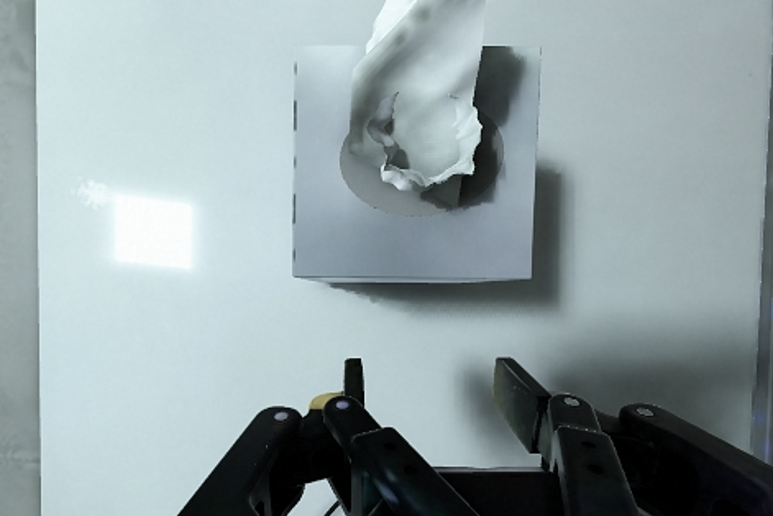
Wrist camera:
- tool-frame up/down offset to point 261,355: down by 4.6cm
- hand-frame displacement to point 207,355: left by 15.1cm / down by 4.6cm / forward by 12.9cm
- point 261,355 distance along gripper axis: 12.9cm
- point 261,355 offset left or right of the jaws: left by 10.7cm
